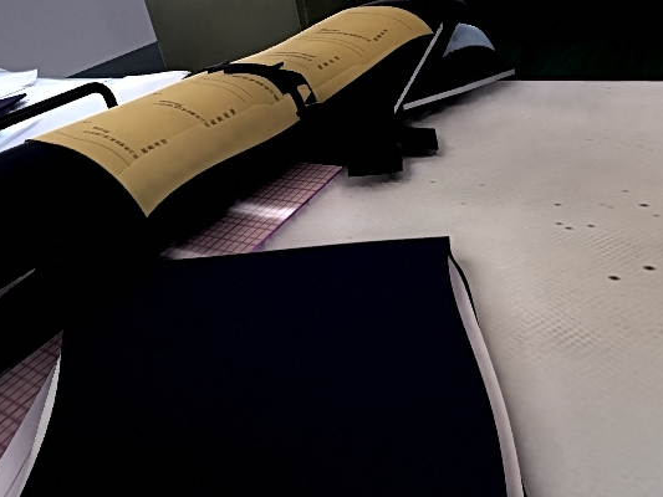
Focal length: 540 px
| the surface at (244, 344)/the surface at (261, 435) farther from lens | surface at (244, 344) |
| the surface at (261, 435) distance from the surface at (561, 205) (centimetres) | 18.6 |
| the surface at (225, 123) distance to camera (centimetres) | 29.1 |
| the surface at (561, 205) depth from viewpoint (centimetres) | 26.9 |
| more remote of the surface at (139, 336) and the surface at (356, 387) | surface at (139, 336) |
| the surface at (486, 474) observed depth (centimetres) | 14.8 |
